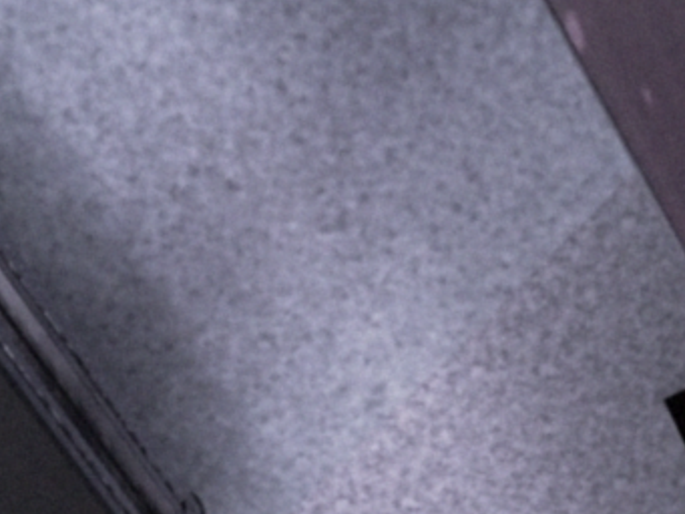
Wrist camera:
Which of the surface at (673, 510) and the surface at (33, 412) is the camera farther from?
surface at (673, 510)

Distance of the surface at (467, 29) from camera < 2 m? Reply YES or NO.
YES.

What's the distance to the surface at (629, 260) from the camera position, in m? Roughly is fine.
1.05

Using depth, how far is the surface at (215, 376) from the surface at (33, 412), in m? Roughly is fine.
0.30

